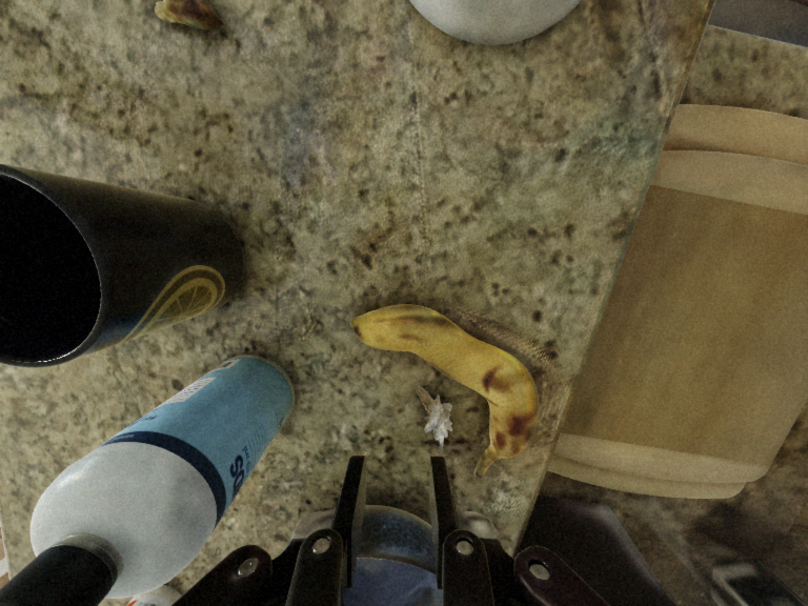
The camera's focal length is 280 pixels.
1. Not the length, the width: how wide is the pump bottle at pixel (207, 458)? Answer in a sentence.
The width across the pump bottle at pixel (207, 458) works out to 65 millimetres.
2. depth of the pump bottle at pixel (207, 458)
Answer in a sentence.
The image puts the pump bottle at pixel (207, 458) at a depth of 132 millimetres.
